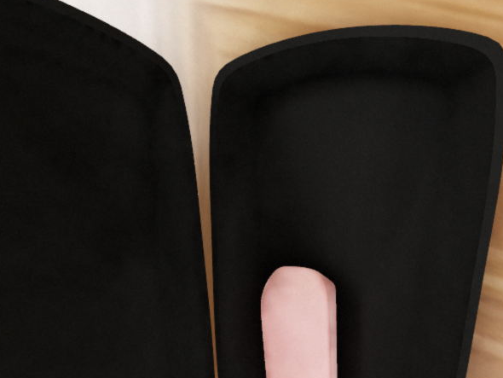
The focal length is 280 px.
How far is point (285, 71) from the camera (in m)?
0.066
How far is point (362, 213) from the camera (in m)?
0.075
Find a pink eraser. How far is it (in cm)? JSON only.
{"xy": [303, 326], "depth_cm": 7.7}
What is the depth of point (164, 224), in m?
0.073
